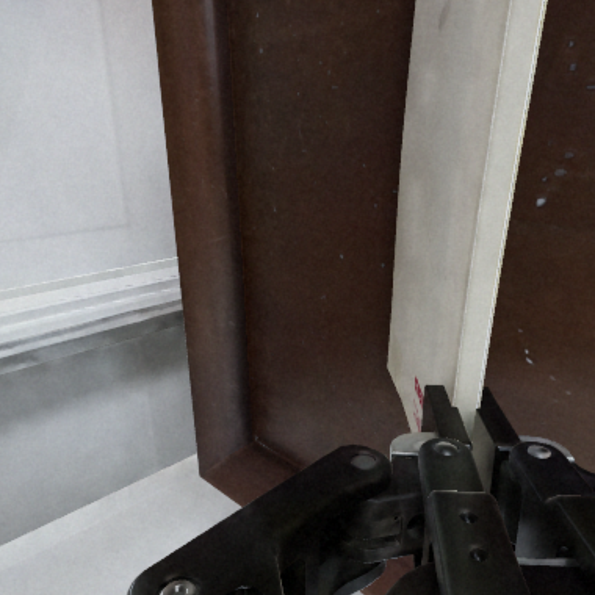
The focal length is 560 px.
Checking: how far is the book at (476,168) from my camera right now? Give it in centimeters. 13.0 centimeters
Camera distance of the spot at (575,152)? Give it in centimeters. 19.6 centimeters
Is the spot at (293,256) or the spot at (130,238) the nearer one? The spot at (293,256)
